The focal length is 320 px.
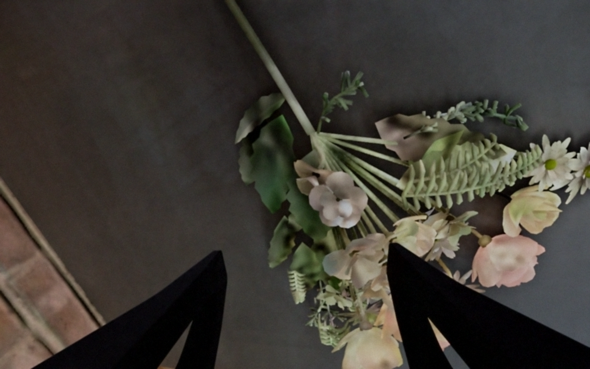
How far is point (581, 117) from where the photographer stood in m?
0.16

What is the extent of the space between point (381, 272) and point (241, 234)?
0.17 m

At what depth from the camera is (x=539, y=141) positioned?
17.5cm

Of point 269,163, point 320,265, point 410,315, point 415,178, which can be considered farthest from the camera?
point 320,265

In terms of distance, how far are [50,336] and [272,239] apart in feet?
1.27

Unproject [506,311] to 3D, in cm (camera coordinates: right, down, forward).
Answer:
(4.2, 2.5, 6.3)

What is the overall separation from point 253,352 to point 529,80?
0.38m

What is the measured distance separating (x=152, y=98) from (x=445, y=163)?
0.714 ft

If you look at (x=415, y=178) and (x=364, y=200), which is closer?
(x=364, y=200)

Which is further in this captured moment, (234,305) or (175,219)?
(234,305)

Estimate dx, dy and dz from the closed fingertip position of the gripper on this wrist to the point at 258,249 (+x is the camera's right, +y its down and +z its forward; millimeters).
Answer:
(-37, 32, 177)

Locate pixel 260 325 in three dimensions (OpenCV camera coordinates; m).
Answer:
(-0.038, 0.155, 0.347)

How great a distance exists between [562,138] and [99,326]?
577 mm

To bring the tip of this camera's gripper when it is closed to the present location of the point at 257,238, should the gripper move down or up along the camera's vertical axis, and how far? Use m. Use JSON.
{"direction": "down", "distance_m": 0.021}

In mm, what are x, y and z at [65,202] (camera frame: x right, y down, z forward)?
(-262, 21, 361)

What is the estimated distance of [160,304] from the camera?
7.3cm

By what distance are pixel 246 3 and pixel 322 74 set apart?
63 mm

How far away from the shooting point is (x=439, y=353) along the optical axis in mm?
89

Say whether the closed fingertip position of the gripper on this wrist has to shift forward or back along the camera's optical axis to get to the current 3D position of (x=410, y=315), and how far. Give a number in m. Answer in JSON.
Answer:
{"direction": "back", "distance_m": 0.018}

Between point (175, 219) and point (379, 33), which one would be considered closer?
point (379, 33)

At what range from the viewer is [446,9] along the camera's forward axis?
16.2 cm

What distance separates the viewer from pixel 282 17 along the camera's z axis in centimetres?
19.0

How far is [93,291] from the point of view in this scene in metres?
0.44

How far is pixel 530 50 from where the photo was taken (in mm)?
158

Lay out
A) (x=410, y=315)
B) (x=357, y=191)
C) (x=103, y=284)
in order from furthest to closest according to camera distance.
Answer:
(x=103, y=284)
(x=357, y=191)
(x=410, y=315)

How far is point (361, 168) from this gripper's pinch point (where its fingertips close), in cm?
8.6

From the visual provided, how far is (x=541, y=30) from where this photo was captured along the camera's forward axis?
15.3 centimetres
